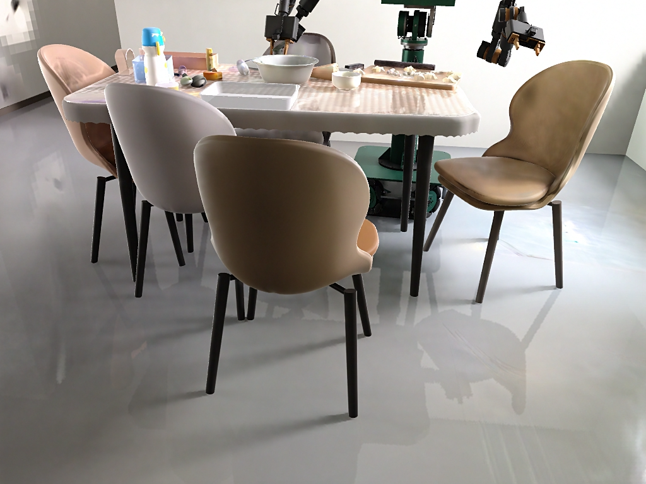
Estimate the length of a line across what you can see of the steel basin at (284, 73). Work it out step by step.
True size ≈ 20.4 cm
Edge pixels: (258, 69), (312, 69)
Size in pixels = 312 - 258 = 54 px
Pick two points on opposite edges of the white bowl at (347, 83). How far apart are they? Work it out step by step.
True size ≈ 10.5 cm
Edge pixels: (331, 80), (360, 80)
Size in pixels = 360 - 331 = 29 px
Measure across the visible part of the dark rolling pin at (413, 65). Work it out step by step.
True size ≈ 26.4 cm
Edge pixels: (374, 62), (435, 67)
Size in pixels = √((435 - 374)² + (67 - 62)²) = 61 px
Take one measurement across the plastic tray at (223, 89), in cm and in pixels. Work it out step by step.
True size ≈ 31.3 cm
Edge pixels: (198, 93), (297, 97)
Size in pixels = √((297 - 198)² + (97 - 93)²) = 99 px
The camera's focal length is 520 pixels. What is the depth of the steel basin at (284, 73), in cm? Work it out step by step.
Depth = focal length · true size / size in pixels = 520 · 20.4 / 54 = 196.4 cm
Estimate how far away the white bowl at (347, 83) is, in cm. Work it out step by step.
Depth = focal length · true size / size in pixels = 520 · 10.5 / 29 = 188.3 cm
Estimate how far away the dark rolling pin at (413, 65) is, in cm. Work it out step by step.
Depth = focal length · true size / size in pixels = 520 · 26.4 / 61 = 225.0 cm
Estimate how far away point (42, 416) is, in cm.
148.0
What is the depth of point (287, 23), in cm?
223.3
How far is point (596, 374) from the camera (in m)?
1.68
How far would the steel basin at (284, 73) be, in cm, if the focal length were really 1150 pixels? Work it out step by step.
Depth = focal length · true size / size in pixels = 1150 · 20.4 / 54 = 434.4 cm
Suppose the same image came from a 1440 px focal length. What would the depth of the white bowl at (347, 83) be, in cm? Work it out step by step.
Depth = focal length · true size / size in pixels = 1440 · 10.5 / 29 = 521.4 cm
